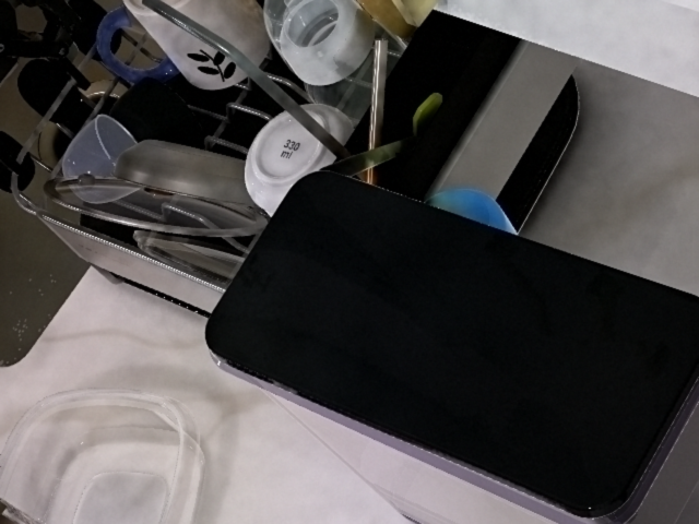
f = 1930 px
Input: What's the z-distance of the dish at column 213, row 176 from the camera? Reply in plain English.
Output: It's about 134 centimetres away.
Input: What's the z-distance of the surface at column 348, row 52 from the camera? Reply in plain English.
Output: It's about 128 centimetres away.
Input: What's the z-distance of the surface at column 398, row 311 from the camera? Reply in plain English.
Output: It's about 105 centimetres away.
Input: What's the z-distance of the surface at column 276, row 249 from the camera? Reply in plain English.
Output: It's about 111 centimetres away.
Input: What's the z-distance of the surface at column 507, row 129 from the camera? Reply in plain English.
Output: It's about 129 centimetres away.
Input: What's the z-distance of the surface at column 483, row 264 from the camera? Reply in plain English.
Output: It's about 104 centimetres away.
